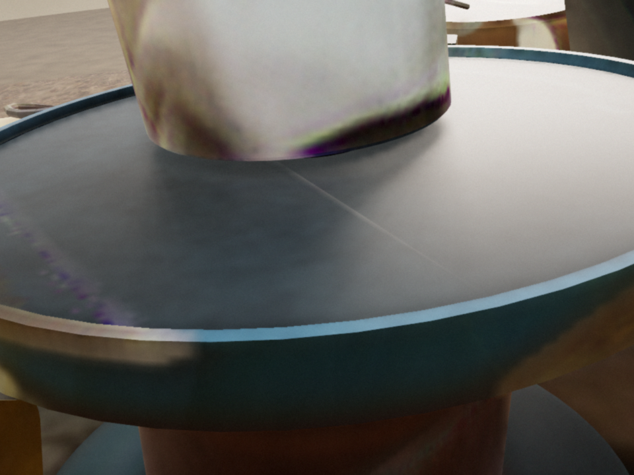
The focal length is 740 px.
Input: What's the distance to the spot at pixel x=580, y=432 from the camera position, in m? No need to be exact. Reply in plain English.
Output: The camera sees the spot at pixel x=580, y=432 at a depth of 0.17 m.
Input: Which has more distance from the camera: the spot at pixel x=140, y=101 or the spot at pixel x=82, y=290? Reply in plain English.
Output: Between the spot at pixel x=82, y=290 and the spot at pixel x=140, y=101, the greater distance from the camera belongs to the spot at pixel x=140, y=101.
Input: Check whether the distance from the camera to the spot at pixel x=123, y=415 is below 0.1 m.
Output: Yep.
Input: The spot at pixel x=252, y=131: more than 0.08 m from the lens or not?
Output: Yep.
Input: distance from camera to the spot at pixel x=360, y=227, in m? No need to be exact. Reply in plain English.
Output: The spot at pixel x=360, y=227 sits 0.09 m from the camera.
